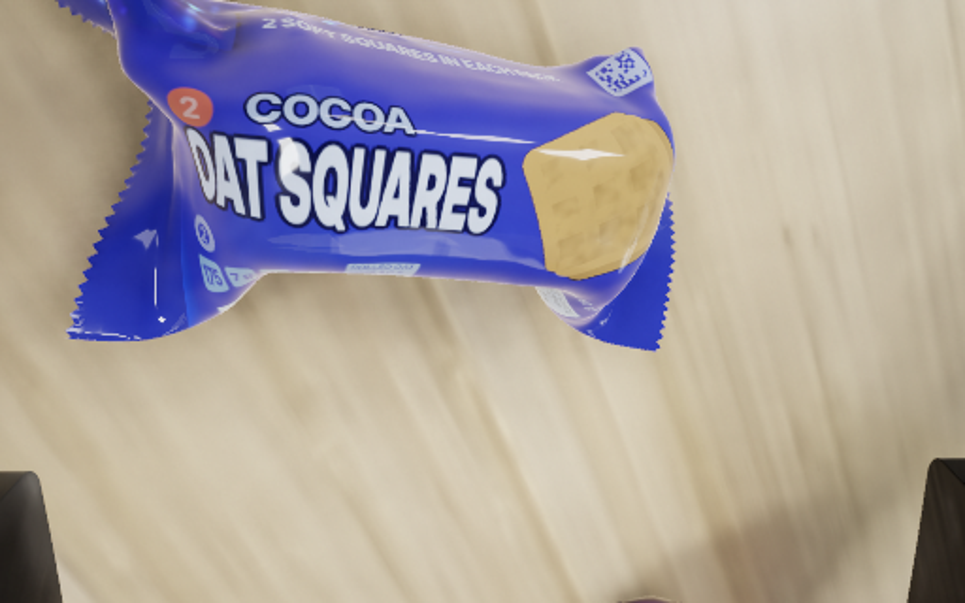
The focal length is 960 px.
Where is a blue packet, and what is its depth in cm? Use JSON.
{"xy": [251, 119], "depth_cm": 15.3}
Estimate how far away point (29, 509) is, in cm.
8.3
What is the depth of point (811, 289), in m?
0.298
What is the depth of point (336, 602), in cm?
24.8
